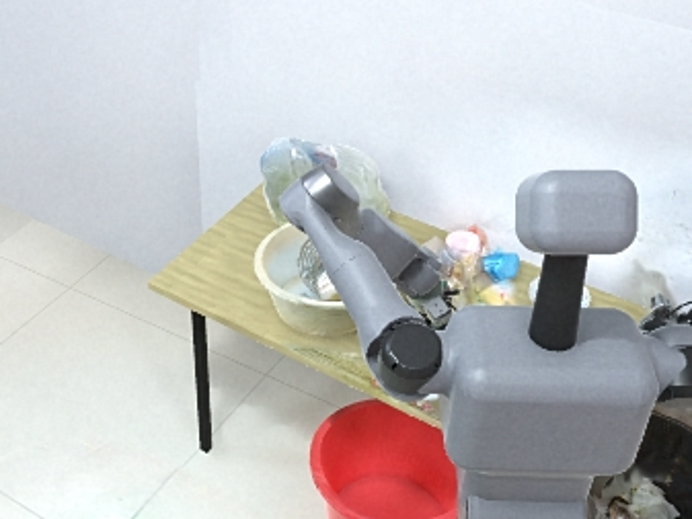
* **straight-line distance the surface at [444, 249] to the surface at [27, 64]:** 160 cm
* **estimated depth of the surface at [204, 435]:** 289 cm
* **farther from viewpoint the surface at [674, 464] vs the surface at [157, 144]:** the surface at [157, 144]
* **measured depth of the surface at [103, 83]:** 311 cm
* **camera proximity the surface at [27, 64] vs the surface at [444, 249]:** the surface at [444, 249]
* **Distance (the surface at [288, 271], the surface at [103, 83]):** 105 cm
